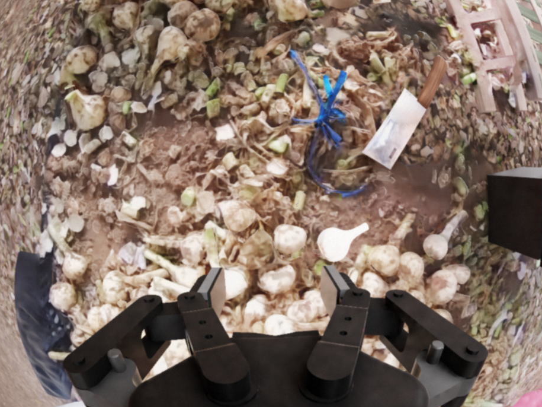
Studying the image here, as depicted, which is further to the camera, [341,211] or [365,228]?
[341,211]

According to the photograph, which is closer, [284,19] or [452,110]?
[284,19]

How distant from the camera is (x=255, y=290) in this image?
1.183ft

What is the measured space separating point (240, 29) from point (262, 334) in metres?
0.400

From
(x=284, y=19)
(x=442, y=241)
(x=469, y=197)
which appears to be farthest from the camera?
(x=469, y=197)

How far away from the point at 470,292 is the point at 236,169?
1.725 ft

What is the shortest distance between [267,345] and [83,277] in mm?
445

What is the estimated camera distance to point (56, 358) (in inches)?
11.17

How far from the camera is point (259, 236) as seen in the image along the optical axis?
29.8 cm

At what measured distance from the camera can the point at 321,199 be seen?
14.01 inches

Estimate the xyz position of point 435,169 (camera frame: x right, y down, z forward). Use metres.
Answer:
(0.285, -0.058, 0.376)

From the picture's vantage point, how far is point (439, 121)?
0.356 meters

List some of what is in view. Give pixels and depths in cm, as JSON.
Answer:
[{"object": "low wooden stool", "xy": [522, 62], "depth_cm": 21.5}, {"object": "dark plastic sheet", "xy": [34, 306], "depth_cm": 31.1}, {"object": "white garlic bulb", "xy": [331, 239], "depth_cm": 32.5}, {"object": "cleaver", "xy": [393, 130], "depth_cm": 33.0}]

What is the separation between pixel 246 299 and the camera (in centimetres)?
34.9

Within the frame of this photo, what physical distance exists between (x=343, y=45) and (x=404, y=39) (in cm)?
12.0

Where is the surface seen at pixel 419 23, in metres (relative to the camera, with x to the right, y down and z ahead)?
(0.275, -0.336, 0.335)

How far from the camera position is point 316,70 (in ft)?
1.078

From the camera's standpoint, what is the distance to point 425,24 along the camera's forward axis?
1.103 ft
